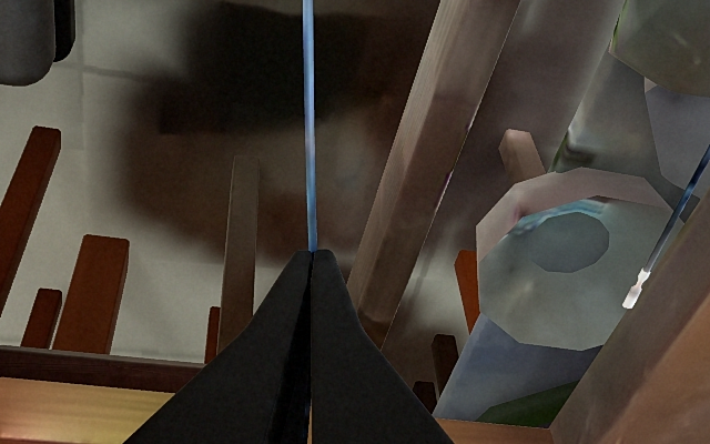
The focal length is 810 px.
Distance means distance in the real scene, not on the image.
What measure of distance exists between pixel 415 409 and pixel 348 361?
0.57 inches

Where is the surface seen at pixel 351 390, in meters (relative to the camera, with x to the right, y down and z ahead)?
(-0.001, 0.022, 0.104)

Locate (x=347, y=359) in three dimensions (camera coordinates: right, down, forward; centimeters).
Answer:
(-0.1, 1.9, 11.1)

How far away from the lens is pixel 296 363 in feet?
0.41

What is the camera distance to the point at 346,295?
0.13 meters

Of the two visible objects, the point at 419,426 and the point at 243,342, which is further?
the point at 243,342

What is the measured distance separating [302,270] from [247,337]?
1.03 inches

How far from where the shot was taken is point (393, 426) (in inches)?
3.77

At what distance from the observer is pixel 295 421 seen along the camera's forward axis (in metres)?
0.14

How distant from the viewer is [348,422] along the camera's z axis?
97 mm

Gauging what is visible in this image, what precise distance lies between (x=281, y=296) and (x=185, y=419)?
0.04 m

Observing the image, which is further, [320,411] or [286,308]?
[286,308]

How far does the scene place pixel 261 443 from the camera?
0.09 m

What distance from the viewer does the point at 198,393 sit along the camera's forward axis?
103mm

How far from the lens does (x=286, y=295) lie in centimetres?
13.1

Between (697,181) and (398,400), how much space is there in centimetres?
12.3

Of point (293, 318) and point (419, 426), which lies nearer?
point (419, 426)
